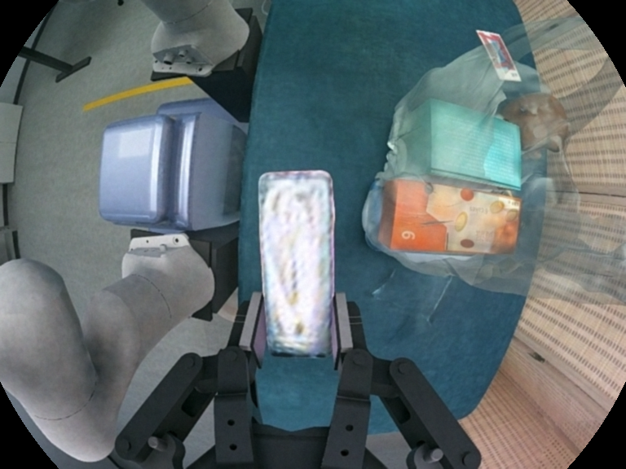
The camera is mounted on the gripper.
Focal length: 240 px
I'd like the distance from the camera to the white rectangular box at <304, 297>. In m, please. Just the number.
0.116
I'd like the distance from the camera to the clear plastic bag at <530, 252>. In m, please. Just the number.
0.116
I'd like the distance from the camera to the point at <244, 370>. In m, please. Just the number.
0.081
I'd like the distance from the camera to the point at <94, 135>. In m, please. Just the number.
1.067
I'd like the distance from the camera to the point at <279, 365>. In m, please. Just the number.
0.470
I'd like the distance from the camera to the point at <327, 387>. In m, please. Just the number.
0.481
